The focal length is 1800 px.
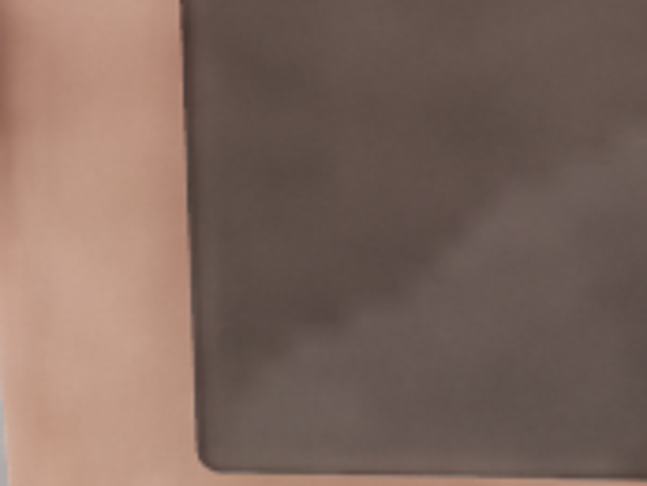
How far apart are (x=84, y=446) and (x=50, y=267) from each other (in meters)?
0.014

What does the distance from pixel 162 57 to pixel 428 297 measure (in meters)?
0.024

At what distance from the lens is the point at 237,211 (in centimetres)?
12.3

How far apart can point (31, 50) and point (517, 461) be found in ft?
0.147

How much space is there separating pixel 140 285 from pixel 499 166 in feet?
0.088

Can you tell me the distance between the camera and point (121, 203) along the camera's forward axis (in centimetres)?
12.5

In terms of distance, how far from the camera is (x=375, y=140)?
12.0cm

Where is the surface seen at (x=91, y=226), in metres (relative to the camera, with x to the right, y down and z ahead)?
(-0.016, -0.001, 0.125)

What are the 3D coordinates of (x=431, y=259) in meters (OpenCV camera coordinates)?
(0.007, 0.001, 0.123)

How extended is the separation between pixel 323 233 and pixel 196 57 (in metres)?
0.015

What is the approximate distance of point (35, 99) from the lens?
122 millimetres

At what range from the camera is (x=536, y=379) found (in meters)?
0.126

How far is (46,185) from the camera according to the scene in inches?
4.89

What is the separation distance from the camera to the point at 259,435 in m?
0.129

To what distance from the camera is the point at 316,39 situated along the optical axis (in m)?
0.118

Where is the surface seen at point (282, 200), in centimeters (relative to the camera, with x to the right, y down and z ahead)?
(-0.3, -0.3, 12.2)

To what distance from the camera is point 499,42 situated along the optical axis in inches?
4.62

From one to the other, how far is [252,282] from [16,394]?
0.82 inches
